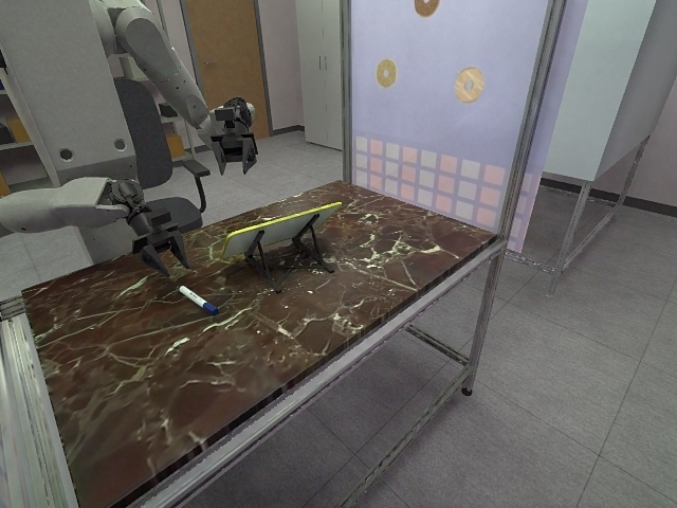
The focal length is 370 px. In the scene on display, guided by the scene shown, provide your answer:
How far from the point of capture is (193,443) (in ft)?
1.839

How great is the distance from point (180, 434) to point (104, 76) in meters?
0.826

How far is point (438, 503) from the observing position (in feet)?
3.805

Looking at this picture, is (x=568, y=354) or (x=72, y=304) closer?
(x=72, y=304)

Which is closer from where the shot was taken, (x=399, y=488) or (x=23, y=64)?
(x=23, y=64)

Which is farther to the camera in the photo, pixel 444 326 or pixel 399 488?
pixel 444 326

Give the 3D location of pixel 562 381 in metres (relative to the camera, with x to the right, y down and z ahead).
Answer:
(0.944, 0.538, 1.545)

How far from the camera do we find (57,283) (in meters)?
0.944

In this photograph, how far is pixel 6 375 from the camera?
735 mm

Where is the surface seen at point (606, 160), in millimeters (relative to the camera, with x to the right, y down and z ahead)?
(1234, -431, 1686)

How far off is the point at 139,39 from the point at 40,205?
0.498 m

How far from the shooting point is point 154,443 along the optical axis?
56.2 cm

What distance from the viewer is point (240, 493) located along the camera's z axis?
3.935 ft

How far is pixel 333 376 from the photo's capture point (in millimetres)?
692

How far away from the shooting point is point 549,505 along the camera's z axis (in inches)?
45.14

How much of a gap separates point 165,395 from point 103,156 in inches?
25.41

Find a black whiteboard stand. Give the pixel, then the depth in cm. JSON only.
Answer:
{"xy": [252, 260], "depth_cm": 99.4}

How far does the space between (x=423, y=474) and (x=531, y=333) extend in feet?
3.047
